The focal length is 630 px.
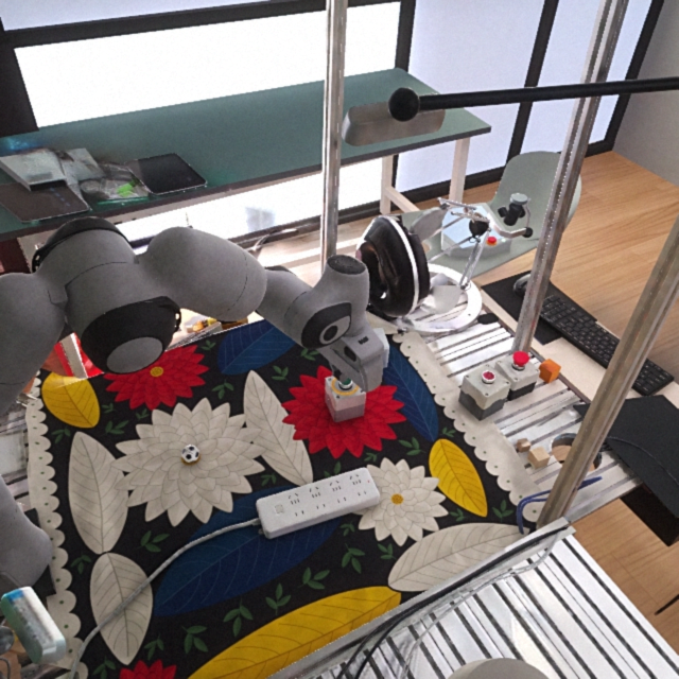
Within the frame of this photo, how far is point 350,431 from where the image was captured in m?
1.337

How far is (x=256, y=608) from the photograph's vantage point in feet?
3.464

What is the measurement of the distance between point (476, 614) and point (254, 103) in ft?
7.028

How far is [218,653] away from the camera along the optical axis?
1.003 m

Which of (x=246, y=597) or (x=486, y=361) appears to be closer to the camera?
(x=246, y=597)

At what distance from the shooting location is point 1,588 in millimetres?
996

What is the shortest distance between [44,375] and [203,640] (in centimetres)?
75.5

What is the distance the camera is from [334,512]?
1.167 meters

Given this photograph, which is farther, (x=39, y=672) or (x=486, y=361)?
(x=486, y=361)

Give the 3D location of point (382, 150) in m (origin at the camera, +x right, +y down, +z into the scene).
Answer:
(0.155, -0.683, 2.266)

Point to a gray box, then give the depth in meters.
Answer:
(337,402), 1.307 meters

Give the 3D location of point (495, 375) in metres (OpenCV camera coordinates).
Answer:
(0.339, 0.077, 1.359)

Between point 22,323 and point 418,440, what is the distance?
0.844 meters

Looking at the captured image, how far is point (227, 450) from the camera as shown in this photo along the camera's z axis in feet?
4.238

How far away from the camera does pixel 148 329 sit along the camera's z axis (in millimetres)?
730

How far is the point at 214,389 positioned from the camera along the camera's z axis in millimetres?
1411

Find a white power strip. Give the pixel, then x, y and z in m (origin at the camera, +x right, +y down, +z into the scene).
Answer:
[320, 503], at (-0.035, 0.306, 1.174)

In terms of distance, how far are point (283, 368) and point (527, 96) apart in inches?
40.21

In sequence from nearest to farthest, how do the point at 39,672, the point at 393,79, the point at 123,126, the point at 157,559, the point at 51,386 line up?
the point at 39,672 < the point at 157,559 < the point at 51,386 < the point at 123,126 < the point at 393,79
